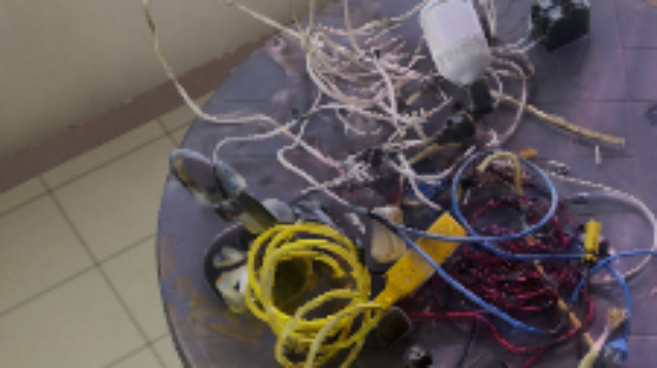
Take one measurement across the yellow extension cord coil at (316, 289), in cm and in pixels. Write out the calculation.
Physical span ≈ 16.0 cm
Edge pixels: (273, 329), (364, 247)
Span in the image = √((364 − 273)² + (329 − 247)²) = 122 px
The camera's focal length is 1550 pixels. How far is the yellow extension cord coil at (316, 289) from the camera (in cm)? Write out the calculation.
Distance = focal length × physical span / span in the image = 1550 × 16.0 / 122 = 203.3 cm
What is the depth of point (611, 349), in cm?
199.9
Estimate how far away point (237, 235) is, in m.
2.080
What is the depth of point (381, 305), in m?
2.017
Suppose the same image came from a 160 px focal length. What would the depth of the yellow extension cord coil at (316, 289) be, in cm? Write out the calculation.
Distance = focal length × physical span / span in the image = 160 × 16.0 / 122 = 21.0 cm
